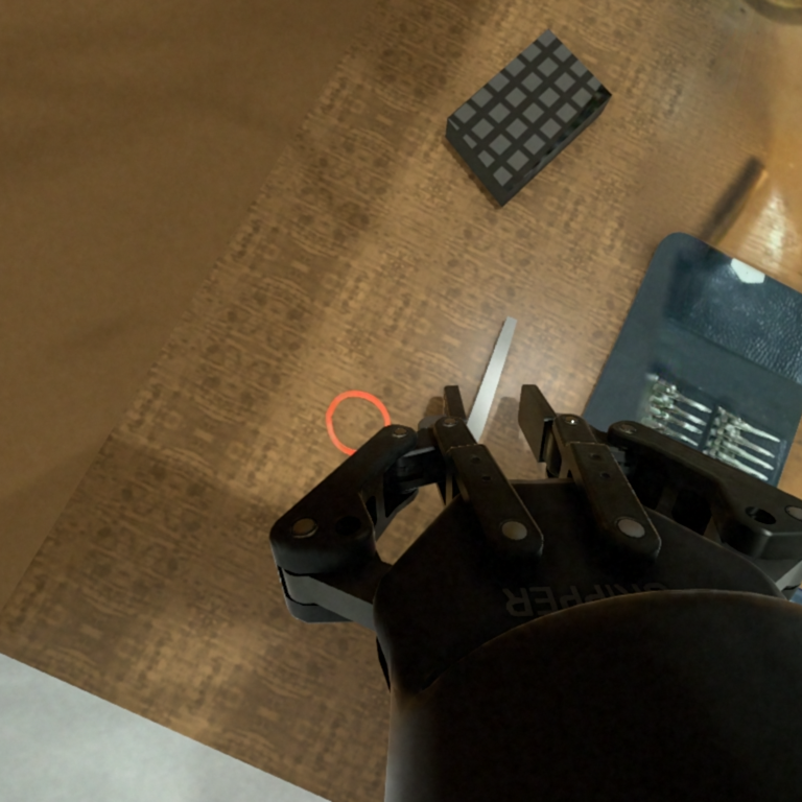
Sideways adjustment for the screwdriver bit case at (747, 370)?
right by 148 millimeters
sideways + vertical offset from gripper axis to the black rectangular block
right by 27 millimeters / up by 135 millimeters
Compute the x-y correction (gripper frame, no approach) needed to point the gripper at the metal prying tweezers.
left by 0 millimeters / up by 2 millimeters
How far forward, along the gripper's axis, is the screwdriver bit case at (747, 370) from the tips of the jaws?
20 millimeters
